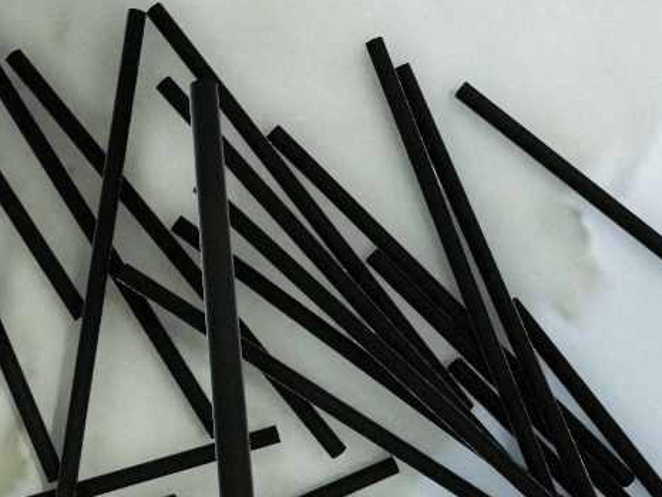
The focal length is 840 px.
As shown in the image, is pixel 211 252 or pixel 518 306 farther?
pixel 518 306

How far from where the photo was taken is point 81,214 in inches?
7.11

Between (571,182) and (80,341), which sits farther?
(571,182)

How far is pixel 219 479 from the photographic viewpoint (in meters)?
0.097

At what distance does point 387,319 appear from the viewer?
18.8 centimetres

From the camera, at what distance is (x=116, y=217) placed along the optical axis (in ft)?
0.588

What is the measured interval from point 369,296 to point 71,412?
0.071 meters

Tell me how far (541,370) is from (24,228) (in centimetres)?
11.9

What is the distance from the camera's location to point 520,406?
0.189 meters

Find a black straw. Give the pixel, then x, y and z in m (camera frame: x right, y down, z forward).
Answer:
[224,326], at (-0.013, 0.010, 0.104)

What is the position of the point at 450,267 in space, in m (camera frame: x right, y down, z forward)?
(0.027, 0.004, 0.191)

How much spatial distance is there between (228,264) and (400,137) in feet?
0.304

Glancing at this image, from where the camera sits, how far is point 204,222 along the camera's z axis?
11.1 centimetres

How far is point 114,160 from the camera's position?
0.178 meters

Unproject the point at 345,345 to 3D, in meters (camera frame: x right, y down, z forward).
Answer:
(0.003, 0.022, 0.188)

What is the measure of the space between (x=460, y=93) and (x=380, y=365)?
6.4 cm

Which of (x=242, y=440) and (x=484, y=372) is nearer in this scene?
(x=242, y=440)

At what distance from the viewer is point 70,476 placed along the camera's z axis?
0.571 ft
